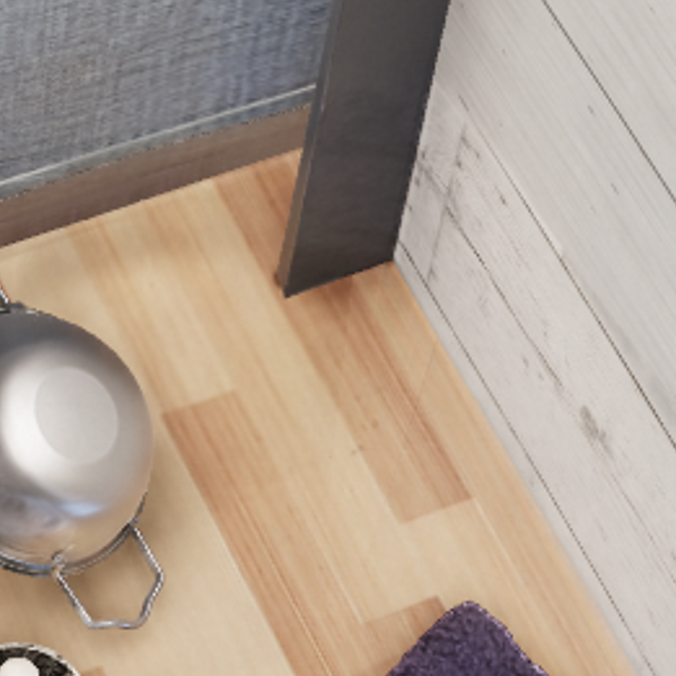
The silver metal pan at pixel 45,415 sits 109.9 cm from the camera.
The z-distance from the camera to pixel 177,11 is 118.5 cm.
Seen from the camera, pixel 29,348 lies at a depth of 110.6 cm.
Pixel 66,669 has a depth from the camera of 109.5 cm.
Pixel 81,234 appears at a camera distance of 122.2 cm.
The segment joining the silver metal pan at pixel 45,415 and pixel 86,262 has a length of 12.8 cm.
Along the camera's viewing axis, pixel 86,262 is 121.5 cm out.
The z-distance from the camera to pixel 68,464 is 109.9 cm.
